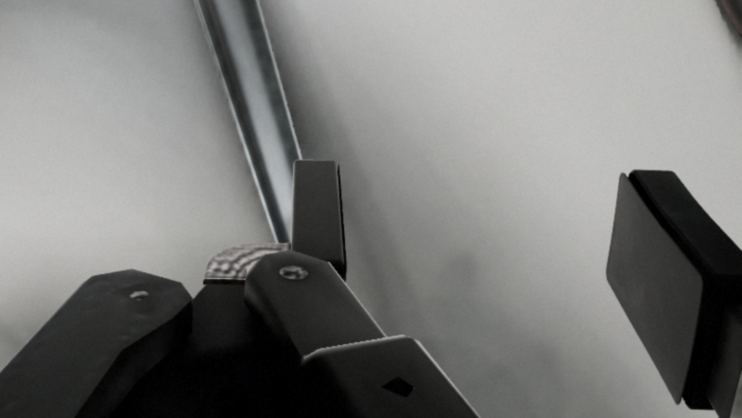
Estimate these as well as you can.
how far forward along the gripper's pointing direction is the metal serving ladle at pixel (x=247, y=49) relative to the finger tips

About 107 millimetres.

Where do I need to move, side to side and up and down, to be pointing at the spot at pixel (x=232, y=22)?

Just 48 millimetres to the left and 3 millimetres up.

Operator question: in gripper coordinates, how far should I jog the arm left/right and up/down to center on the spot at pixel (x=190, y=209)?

The sideways and vertical offset from the gripper's axis to the spot at pixel (x=190, y=209) is 61 millimetres to the left and 53 millimetres down.

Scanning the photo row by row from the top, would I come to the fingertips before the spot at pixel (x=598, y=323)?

Yes.

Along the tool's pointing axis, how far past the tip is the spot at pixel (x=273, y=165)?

Still 91 millimetres.

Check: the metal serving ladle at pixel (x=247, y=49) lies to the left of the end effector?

Yes.

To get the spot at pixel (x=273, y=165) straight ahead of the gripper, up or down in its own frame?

To aim directly at the spot at pixel (x=273, y=165), the end effector must shift, in its own frame, down.

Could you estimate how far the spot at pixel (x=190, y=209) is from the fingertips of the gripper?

132 millimetres away.

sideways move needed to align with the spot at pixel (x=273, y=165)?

36 millimetres to the left to line up with the spot at pixel (x=273, y=165).

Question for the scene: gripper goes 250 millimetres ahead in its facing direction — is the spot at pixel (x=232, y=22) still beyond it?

No.

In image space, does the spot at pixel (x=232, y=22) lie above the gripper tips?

Yes.

